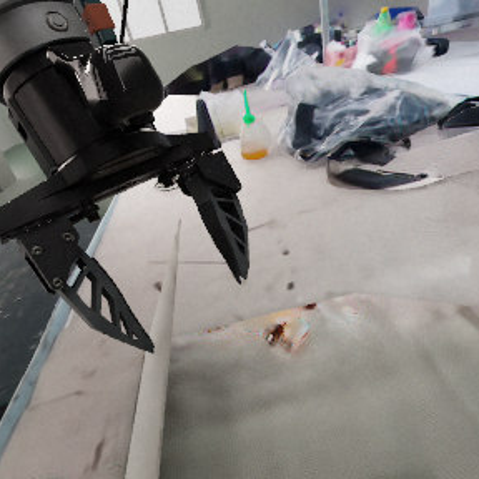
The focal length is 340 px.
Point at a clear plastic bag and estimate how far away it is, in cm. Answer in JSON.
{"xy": [316, 103], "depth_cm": 82.2}
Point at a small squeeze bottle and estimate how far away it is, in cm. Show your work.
Location: (251, 133)
Opposite edges: (256, 116), (256, 159)
Apparent span = 159 - 116 = 43 px
Physical span ≈ 9.4 cm
Distance = focal length * physical span / apparent span = 340 * 9.4 / 43 = 74.3 cm
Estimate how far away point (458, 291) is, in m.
0.34
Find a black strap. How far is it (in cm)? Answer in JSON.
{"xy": [351, 180], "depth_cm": 56.9}
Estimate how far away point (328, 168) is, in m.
0.65
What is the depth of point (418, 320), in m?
0.31
